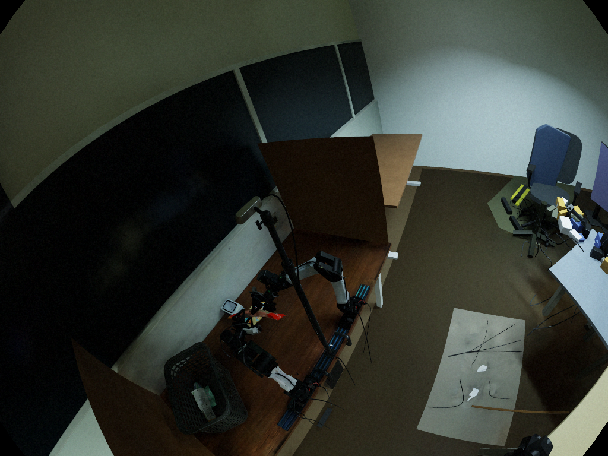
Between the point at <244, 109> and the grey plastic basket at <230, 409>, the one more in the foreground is the grey plastic basket at <230, 409>.
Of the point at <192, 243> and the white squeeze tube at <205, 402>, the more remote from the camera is the point at <192, 243>.
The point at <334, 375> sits 1.56 m from the camera.
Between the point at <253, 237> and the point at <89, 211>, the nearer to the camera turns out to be the point at <89, 211>.
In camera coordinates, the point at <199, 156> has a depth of 1.27 m.
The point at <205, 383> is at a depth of 1.13 m.
